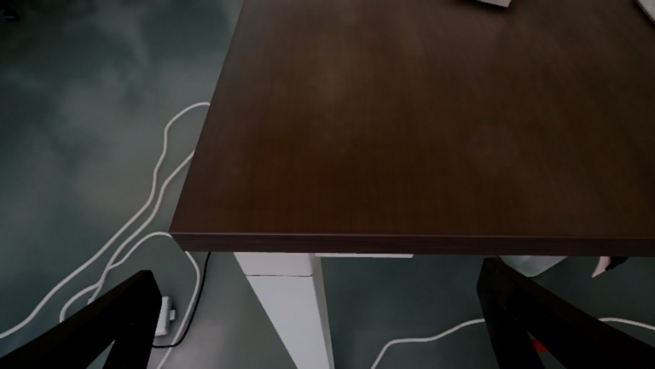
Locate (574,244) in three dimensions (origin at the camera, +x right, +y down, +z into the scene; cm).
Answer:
(13.0, 3.2, 19.0)

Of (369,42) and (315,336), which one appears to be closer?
(369,42)

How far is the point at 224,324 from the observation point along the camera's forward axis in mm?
890

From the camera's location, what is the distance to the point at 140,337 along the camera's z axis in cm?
10.0

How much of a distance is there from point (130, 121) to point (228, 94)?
1273 mm

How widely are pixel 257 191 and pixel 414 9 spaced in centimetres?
22.8

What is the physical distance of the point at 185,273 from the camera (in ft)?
3.187

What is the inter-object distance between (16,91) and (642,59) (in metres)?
1.926

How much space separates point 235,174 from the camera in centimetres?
21.4

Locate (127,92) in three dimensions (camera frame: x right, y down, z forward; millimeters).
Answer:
(-795, -364, 1436)

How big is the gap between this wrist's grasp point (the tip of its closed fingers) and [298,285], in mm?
177

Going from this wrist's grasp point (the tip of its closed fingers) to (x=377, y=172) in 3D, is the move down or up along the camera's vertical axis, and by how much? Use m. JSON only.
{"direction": "up", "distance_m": 0.036}

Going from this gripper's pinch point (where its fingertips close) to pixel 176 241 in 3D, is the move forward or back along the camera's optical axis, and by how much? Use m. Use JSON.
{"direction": "forward", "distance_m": 0.087}

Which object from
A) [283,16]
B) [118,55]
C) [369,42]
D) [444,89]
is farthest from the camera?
[118,55]

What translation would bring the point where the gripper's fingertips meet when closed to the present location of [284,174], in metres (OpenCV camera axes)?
(-0.023, -0.035, 0.101)

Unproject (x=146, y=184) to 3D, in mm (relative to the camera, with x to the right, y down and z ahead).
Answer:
(-580, 1, 1156)

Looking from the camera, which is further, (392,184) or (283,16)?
(283,16)

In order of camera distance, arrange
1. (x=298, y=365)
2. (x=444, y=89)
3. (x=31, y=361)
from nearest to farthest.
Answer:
(x=31, y=361), (x=444, y=89), (x=298, y=365)

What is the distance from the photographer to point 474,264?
965 millimetres

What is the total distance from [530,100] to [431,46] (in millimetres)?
87

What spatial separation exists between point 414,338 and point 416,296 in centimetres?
10.5

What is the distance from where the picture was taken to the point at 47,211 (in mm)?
1105

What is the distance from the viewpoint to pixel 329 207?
198 millimetres

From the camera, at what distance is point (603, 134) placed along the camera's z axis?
0.738 feet

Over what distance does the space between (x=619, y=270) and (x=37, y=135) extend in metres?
1.888

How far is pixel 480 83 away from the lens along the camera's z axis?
0.258 m

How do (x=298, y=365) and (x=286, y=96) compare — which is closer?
(x=286, y=96)
